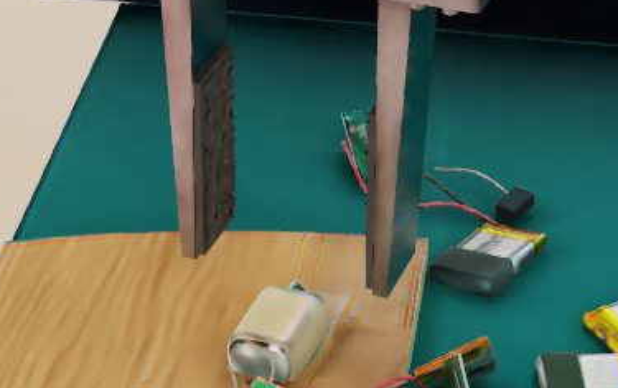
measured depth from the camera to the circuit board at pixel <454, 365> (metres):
0.683
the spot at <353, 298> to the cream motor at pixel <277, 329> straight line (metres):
0.041
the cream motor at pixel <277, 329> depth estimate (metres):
0.706
